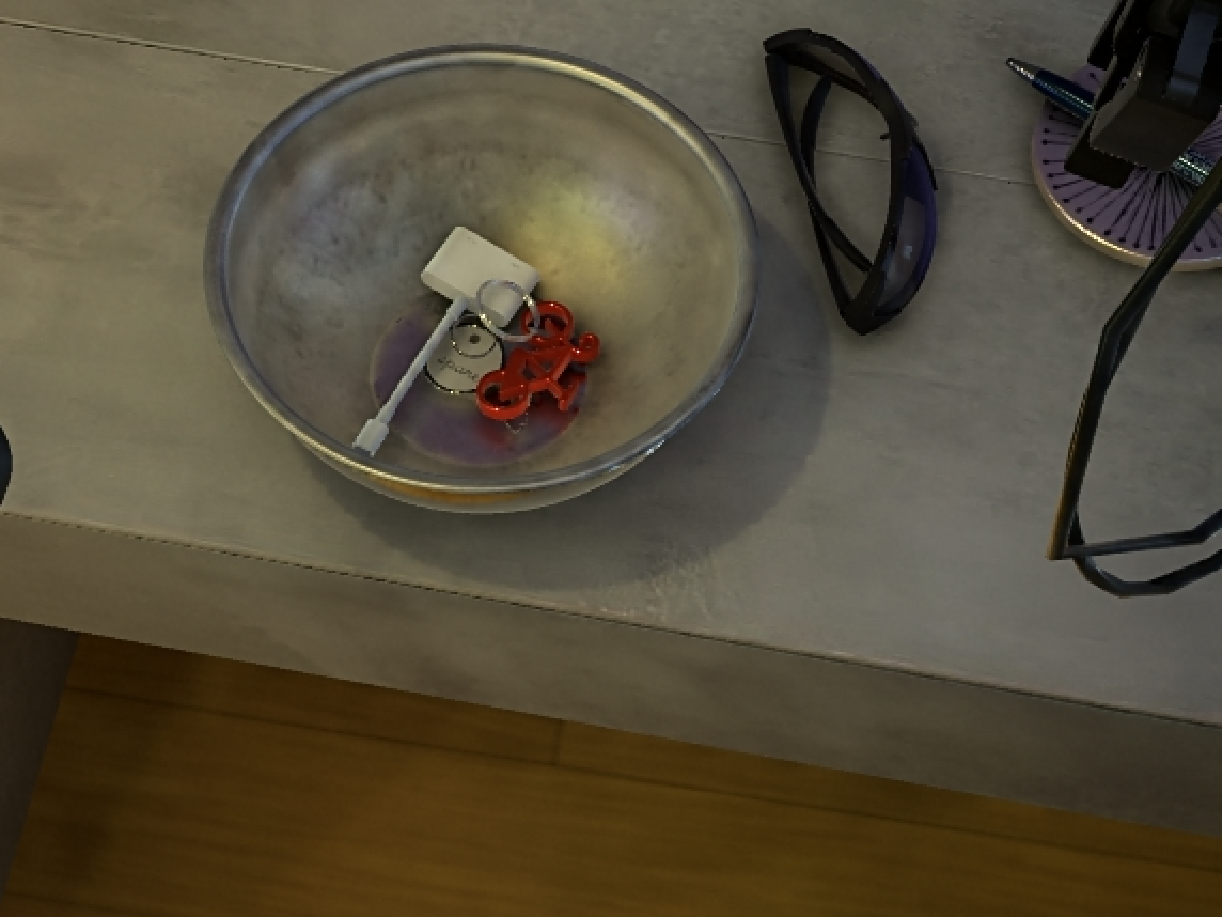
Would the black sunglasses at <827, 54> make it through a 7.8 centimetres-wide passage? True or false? True
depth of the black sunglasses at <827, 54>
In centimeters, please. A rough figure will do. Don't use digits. One hundred thirty-nine centimetres
